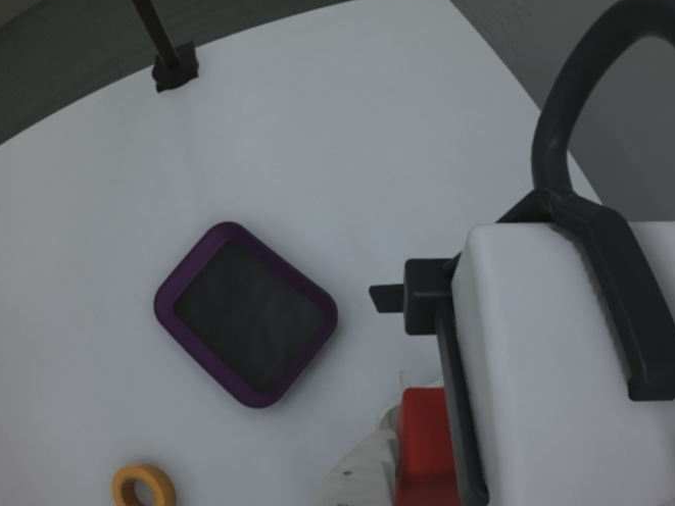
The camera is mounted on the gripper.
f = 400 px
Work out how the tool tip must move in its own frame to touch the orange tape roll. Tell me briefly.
Approximately 6.8in left, 5.0in down and 3.6in forward.

